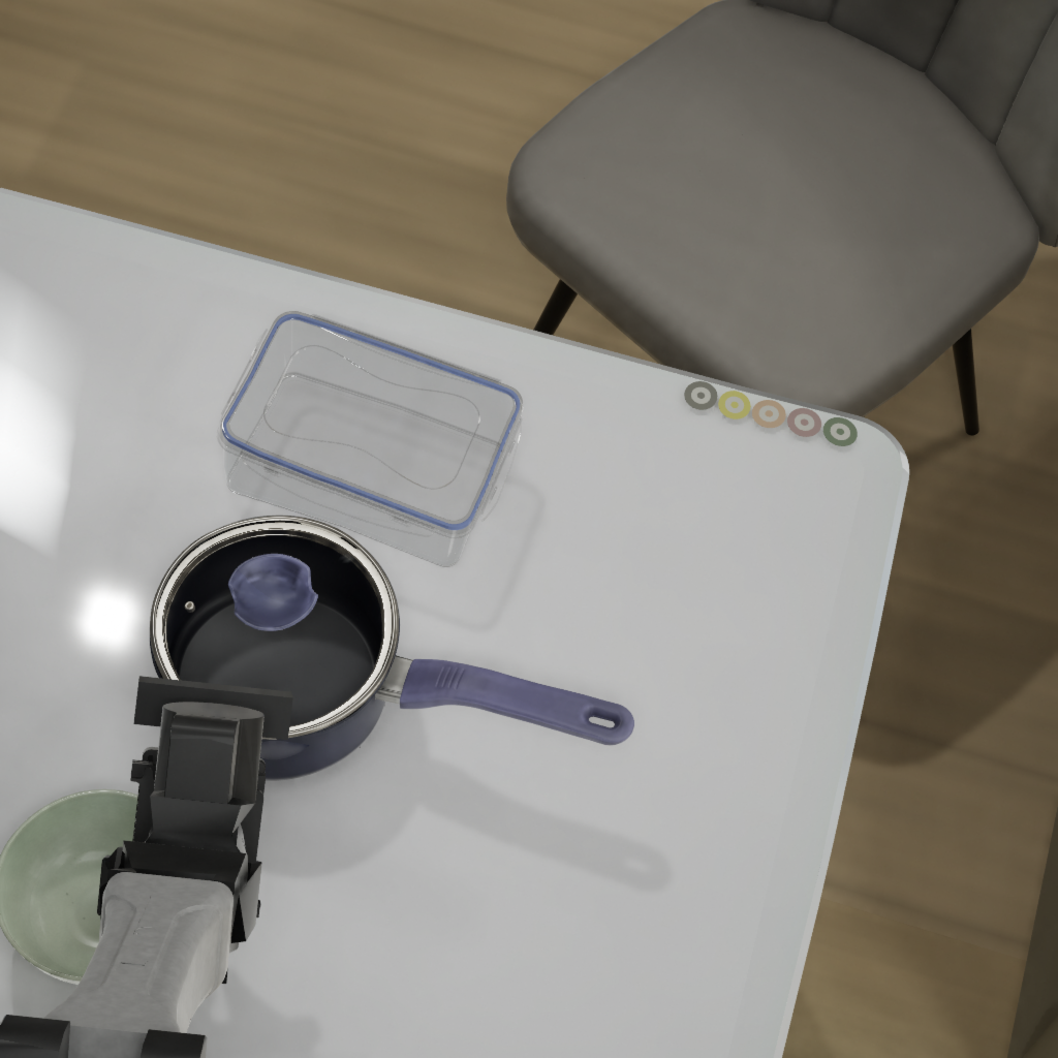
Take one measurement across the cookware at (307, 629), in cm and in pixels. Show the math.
Real size: about 16.6 cm
Edges: (170, 565), (389, 668)
Size in pixels = sqrt((389 - 170)^2 + (668 - 565)^2) = 242 px
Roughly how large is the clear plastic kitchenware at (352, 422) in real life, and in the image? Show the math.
Real size: about 20.7 cm
Edges: (237, 381), (507, 477)
Size in pixels = sqrt((507 - 237)^2 + (477 - 381)^2) = 287 px
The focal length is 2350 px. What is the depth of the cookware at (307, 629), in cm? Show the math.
Depth = focal length * real size / size in pixels = 2350 * 16.6 / 242 = 161.2 cm
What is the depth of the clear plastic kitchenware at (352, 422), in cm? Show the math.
Depth = focal length * real size / size in pixels = 2350 * 20.7 / 287 = 169.5 cm
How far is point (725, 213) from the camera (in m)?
2.223
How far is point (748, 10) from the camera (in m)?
2.362
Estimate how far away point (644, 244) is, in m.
2.203
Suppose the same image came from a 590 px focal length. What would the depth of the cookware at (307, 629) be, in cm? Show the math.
Depth = focal length * real size / size in pixels = 590 * 16.6 / 242 = 40.5 cm
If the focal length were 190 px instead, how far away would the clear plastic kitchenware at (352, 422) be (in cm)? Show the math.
Depth = focal length * real size / size in pixels = 190 * 20.7 / 287 = 13.7 cm
